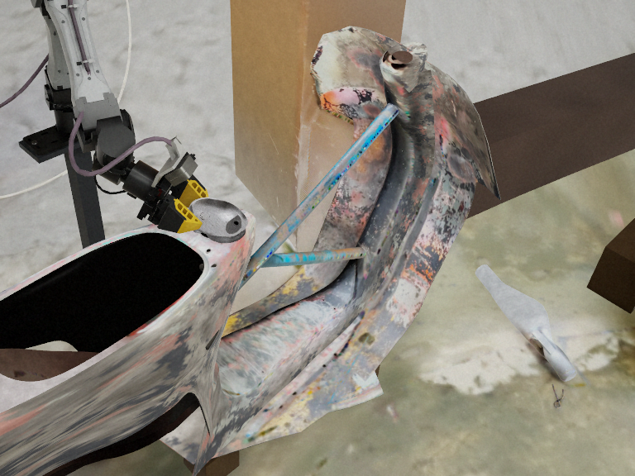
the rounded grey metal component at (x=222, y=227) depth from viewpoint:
1.20 m
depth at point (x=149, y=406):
1.15 m
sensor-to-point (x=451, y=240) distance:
1.62 m
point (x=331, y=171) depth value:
1.44 m
